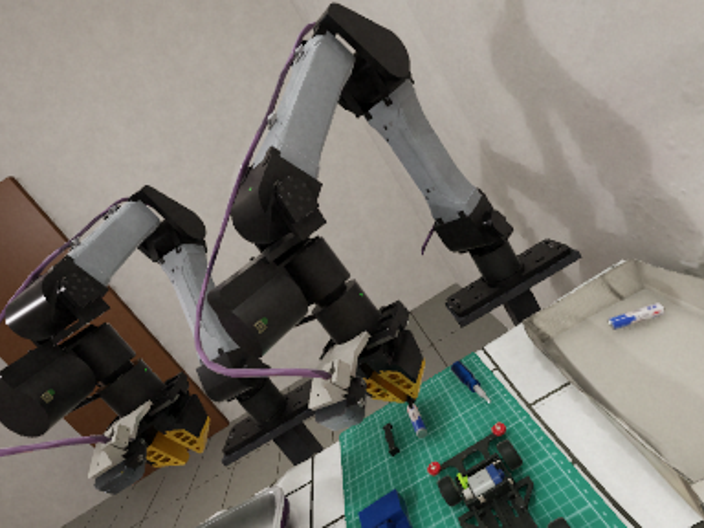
- How far is the blue screwdriver near (475, 385) from me, looking through this camera?
- It's about 43.3 cm away.
- What's the camera's distance to pixel (664, 246)?
- I'd estimate 48.0 cm.
- how far away is the black toy car chassis near (486, 481) from the camera in this shot
- Close to 31.7 cm.
- what depth is pixel (362, 365) at
- Pixel (362, 365) sits about 38.3 cm away.
- Work out how far pixel (382, 516) is from the camera's viewpoint.
- About 35.0 cm from the camera.
- Quick one: pixel (426, 187) nearer the lens than pixel (461, 442)?
- nope
